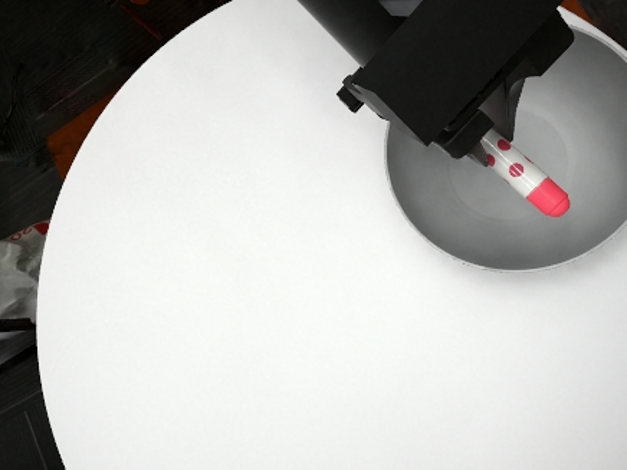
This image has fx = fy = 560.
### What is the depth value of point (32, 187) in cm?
About 147.0 centimeters.

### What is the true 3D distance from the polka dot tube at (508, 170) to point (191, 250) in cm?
About 29.3 centimeters.

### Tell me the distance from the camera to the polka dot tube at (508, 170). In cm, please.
About 33.2 centimeters.

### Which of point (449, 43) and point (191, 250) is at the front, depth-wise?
Point (449, 43).

